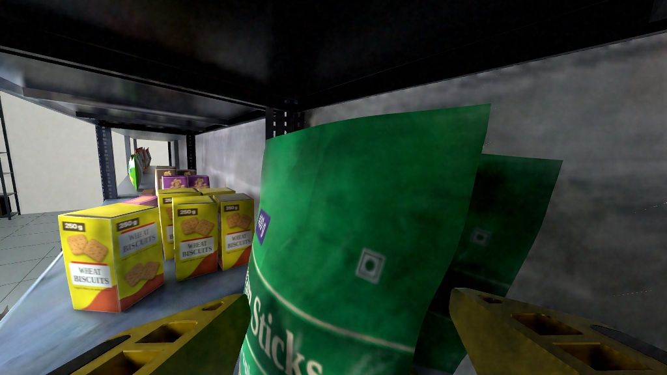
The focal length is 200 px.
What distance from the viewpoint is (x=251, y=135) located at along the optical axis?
2.024 ft

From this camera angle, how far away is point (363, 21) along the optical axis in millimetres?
144

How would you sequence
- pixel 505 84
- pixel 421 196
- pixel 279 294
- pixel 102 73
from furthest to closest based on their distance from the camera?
pixel 102 73
pixel 505 84
pixel 279 294
pixel 421 196

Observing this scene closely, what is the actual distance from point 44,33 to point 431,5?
34.5 centimetres

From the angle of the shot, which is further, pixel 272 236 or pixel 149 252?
pixel 149 252

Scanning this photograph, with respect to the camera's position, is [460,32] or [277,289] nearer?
[277,289]

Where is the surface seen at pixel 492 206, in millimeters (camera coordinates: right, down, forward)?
(98, 12, 122)

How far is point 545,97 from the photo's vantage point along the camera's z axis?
0.518 ft

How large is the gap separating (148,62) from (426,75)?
31.8 cm

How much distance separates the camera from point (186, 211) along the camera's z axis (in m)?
0.41

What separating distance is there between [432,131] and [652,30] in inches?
6.40

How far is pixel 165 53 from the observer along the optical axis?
21.4cm

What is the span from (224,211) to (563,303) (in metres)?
0.52

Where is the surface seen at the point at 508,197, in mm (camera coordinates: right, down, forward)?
(102, 6, 115)

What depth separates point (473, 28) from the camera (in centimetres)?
14.4

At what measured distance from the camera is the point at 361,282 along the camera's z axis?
0.07 meters

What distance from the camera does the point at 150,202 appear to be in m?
0.72
